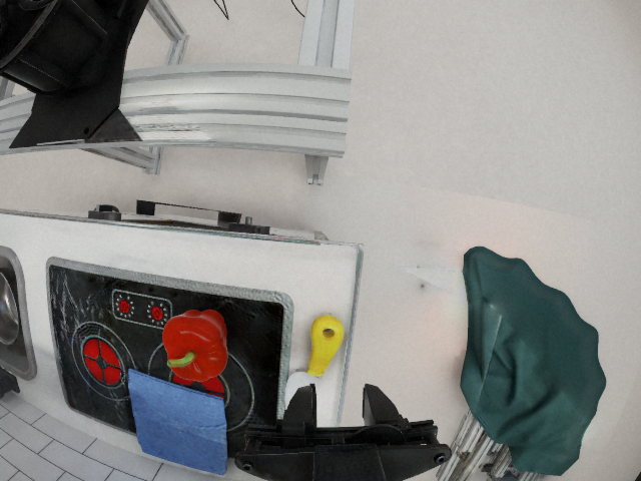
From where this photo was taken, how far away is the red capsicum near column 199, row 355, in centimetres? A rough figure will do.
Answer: 18
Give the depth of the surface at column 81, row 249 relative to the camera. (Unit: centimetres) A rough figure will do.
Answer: 23
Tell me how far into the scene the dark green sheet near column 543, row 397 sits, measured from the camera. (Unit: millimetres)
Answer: 709
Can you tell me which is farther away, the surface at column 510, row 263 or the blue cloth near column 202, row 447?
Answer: surface at column 510, row 263
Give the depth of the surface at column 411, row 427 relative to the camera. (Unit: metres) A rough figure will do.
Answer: 0.13
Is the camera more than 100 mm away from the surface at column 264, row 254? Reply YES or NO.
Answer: YES
